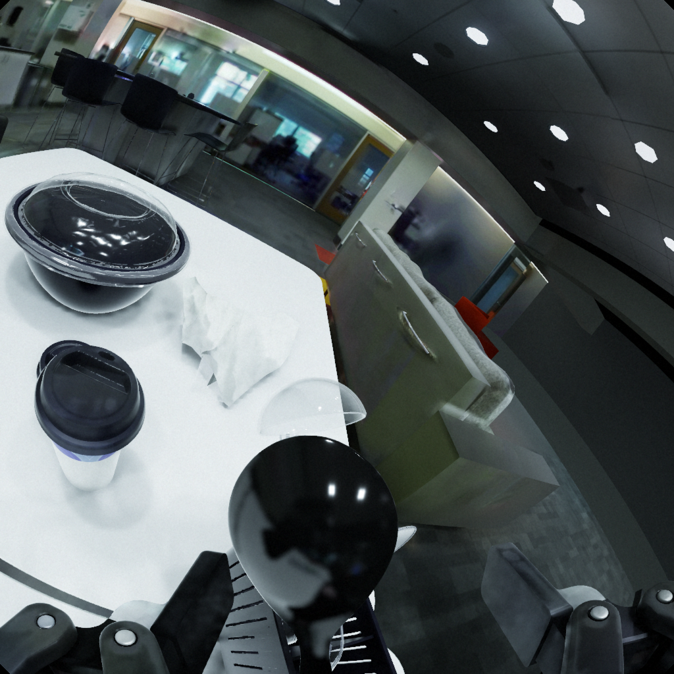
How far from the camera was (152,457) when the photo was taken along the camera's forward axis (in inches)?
9.75

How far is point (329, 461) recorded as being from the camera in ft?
0.31

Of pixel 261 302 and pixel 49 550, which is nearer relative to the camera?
pixel 49 550

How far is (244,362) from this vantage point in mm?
412

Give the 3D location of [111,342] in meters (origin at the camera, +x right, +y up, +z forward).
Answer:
(-0.259, -0.006, 0.310)

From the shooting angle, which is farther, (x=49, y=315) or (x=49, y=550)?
(x=49, y=315)

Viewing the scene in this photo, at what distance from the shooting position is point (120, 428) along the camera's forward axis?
0.15 m

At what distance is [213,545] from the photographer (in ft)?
0.72

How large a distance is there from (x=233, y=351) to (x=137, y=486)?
22.8 centimetres

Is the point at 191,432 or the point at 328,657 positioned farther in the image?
the point at 191,432

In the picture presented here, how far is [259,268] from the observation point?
0.72 metres

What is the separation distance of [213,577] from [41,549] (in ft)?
0.66

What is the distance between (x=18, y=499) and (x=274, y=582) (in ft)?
0.73

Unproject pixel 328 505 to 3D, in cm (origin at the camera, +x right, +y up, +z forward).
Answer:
(-0.2, -4.9, 8.6)

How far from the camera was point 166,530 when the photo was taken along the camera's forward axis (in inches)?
8.02

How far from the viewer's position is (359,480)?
0.09m

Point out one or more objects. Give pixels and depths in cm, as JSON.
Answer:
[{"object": "black spoon", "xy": [326, 551], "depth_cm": 8.2}, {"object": "white tissue", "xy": [233, 351], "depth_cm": 41.6}, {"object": "clear spoon", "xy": [343, 407], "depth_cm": 13.8}, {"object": "black bowl", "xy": [85, 253], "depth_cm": 24.4}]

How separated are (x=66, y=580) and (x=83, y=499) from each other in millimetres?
70
